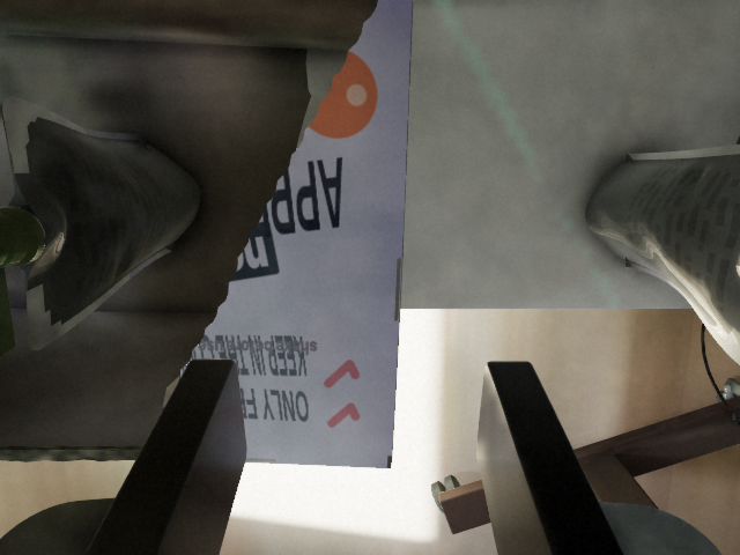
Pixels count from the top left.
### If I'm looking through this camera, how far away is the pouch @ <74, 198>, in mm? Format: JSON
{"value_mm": 174}

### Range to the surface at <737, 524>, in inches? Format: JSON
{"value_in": 41.4}

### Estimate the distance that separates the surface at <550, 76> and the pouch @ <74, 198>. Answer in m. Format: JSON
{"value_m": 0.215}

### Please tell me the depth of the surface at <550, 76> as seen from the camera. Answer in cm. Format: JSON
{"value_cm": 25.3}

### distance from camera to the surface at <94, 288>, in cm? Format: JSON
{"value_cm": 19.1}

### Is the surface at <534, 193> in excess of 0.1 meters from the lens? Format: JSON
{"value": true}

